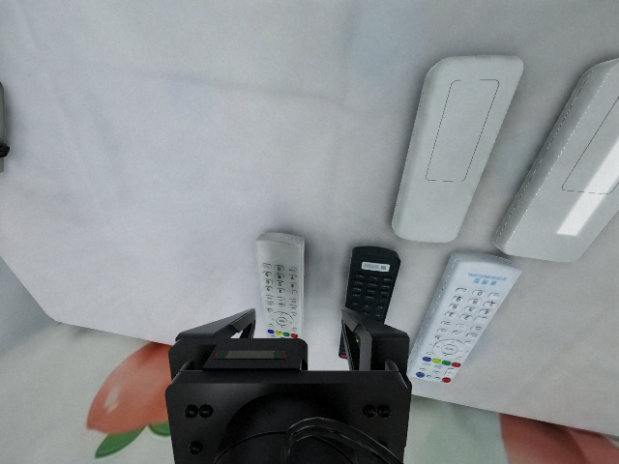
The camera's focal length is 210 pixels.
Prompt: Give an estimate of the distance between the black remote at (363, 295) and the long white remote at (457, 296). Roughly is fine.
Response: 0.09 meters

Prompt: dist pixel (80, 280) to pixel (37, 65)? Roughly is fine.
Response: 0.29 meters

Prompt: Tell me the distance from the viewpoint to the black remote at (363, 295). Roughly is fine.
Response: 0.22 meters

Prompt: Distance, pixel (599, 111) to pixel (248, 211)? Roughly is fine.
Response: 0.26 meters

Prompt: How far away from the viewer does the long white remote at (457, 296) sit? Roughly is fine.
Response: 0.19 meters

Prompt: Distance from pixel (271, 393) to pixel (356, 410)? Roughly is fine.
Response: 0.04 meters

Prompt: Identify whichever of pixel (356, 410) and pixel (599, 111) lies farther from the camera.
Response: pixel (599, 111)

